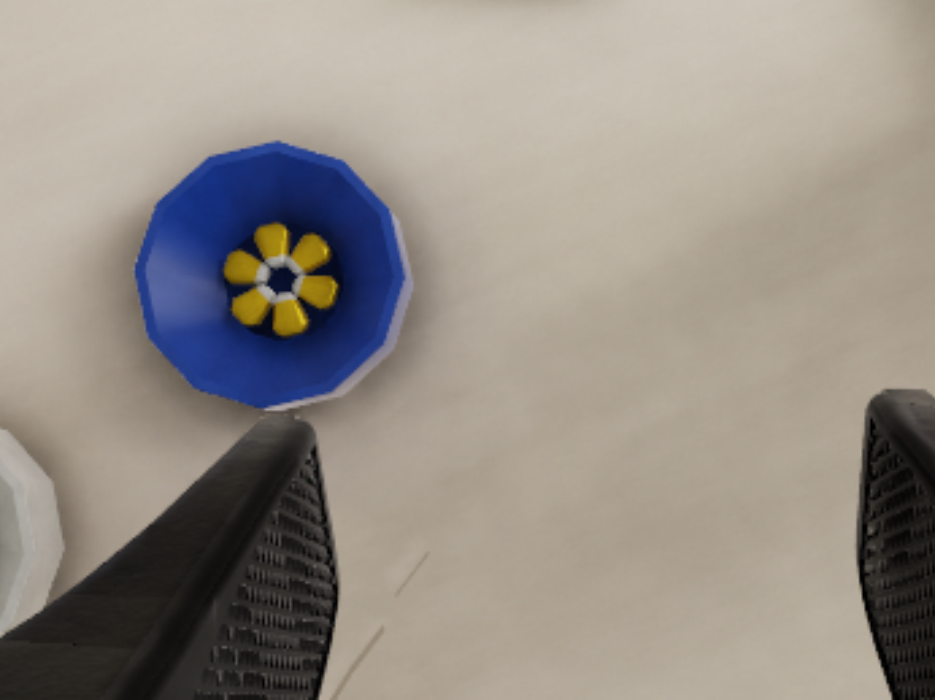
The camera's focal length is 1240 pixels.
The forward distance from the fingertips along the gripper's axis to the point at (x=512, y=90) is 186 millimetres.
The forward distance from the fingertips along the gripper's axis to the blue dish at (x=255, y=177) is 160 millimetres.
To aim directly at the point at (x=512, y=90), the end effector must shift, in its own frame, down.
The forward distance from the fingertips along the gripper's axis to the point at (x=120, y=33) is 195 millimetres.
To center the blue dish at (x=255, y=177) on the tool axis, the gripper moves 73 millimetres left and 27 millimetres down.
